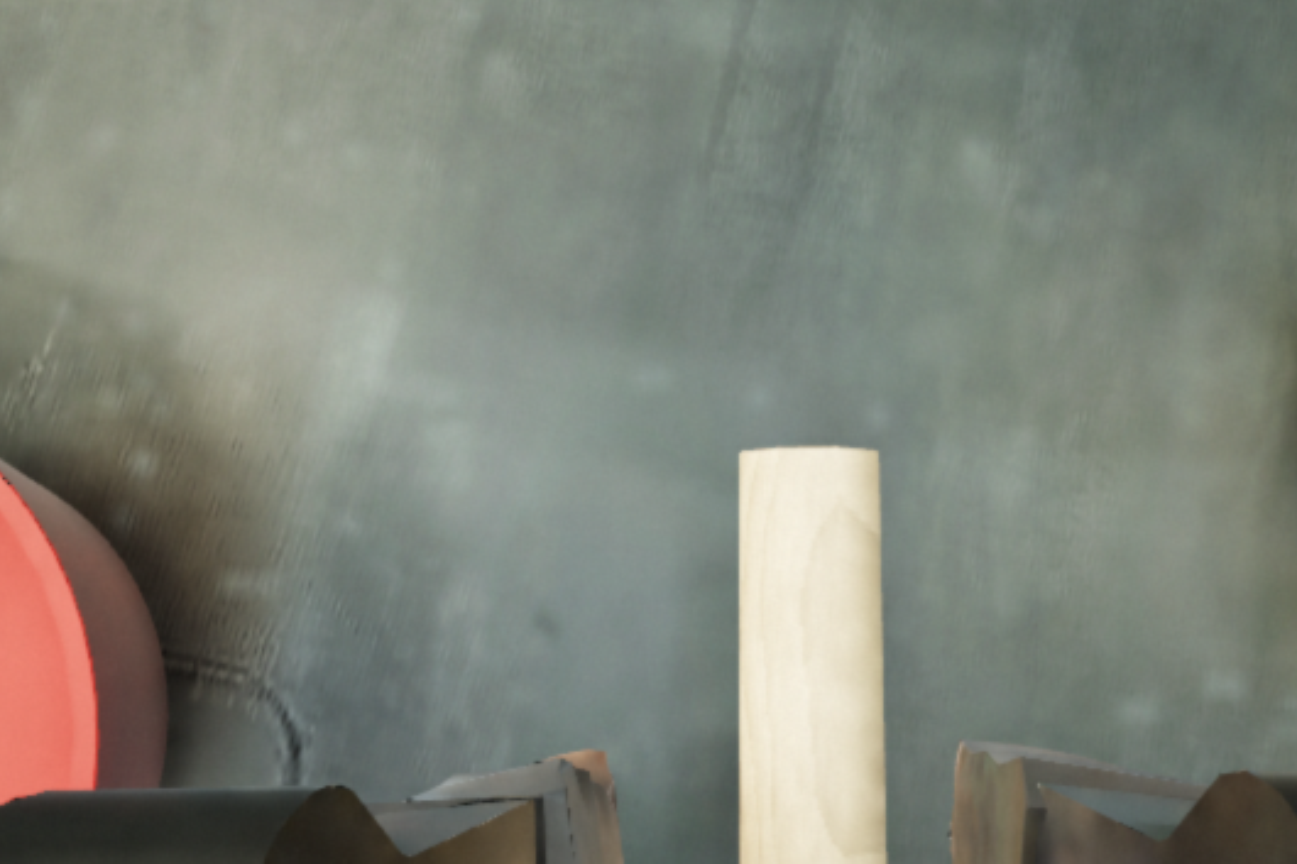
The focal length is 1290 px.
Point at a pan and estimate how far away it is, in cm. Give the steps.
Location: (823, 750)
Edges: (739, 654), (882, 654)
Size in the image = 882 - 739 = 143 px
Physical size: about 1.7 cm
Depth = focal length * physical size / size in the image = 1290 * 1.7 / 143 = 15.3 cm
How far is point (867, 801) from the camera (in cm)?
15.0
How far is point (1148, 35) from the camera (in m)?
0.228
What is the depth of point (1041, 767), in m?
0.113
